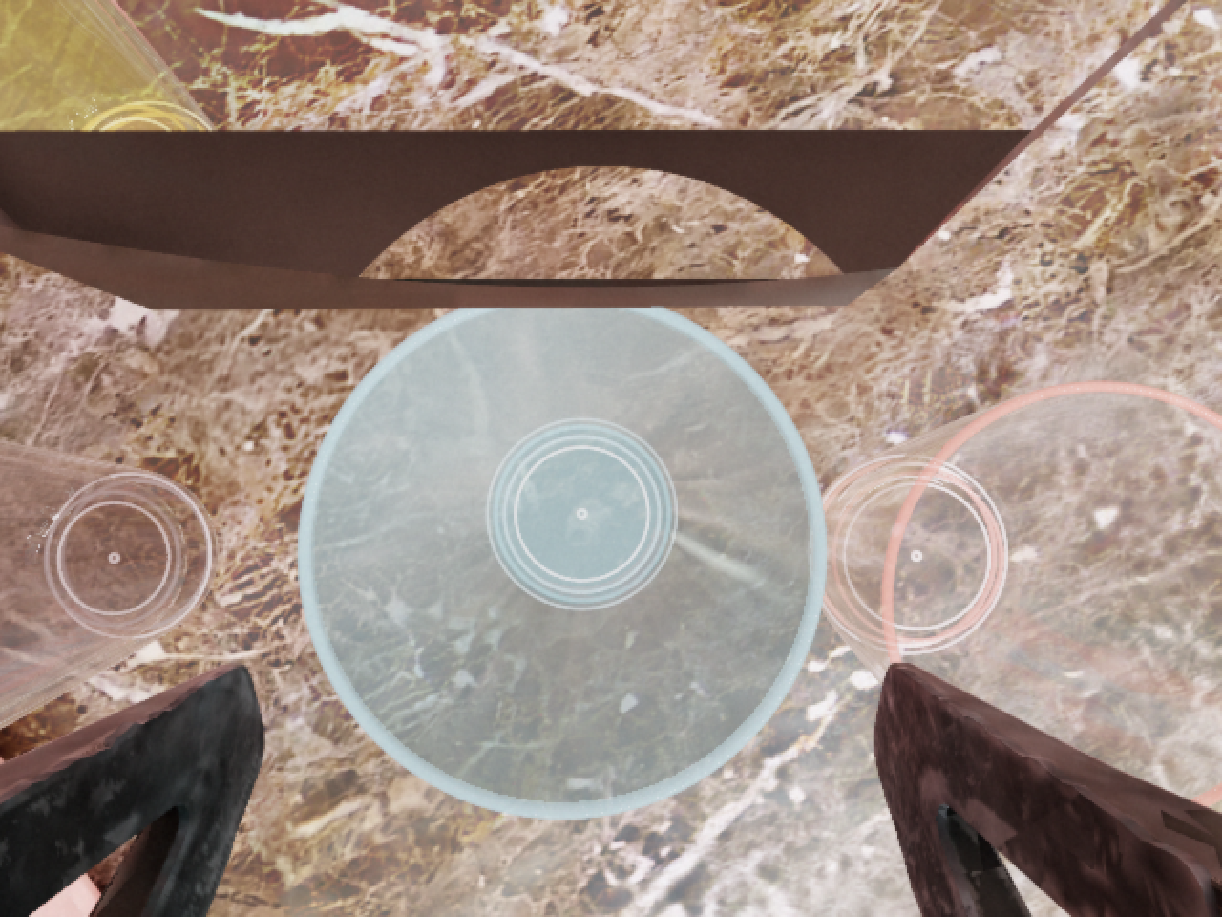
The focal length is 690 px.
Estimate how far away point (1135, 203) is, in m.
0.220
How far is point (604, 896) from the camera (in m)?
0.215
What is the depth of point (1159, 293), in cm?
22.0
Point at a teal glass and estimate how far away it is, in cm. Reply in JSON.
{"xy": [485, 474], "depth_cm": 19.4}
